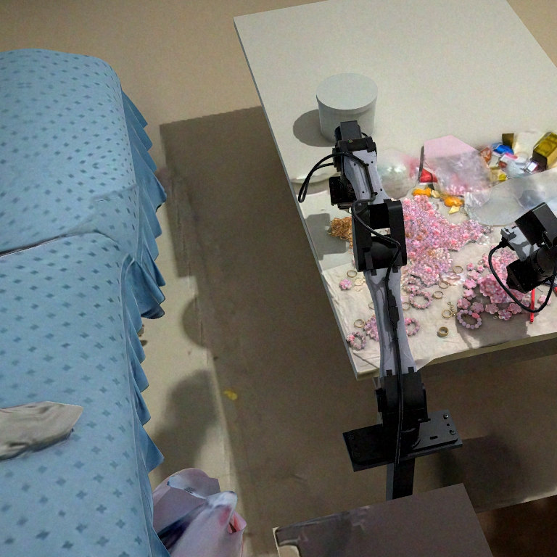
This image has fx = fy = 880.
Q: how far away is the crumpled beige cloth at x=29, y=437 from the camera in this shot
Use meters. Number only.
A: 1.73
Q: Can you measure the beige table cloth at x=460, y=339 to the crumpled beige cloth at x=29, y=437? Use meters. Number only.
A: 0.89
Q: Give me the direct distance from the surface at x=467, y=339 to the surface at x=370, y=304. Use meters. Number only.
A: 0.22
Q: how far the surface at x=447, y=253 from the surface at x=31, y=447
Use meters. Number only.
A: 0.97
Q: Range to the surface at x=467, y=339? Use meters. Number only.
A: 1.81
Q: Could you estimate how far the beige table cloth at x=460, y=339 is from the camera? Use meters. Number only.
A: 1.81
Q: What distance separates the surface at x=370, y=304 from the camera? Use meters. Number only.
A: 1.89
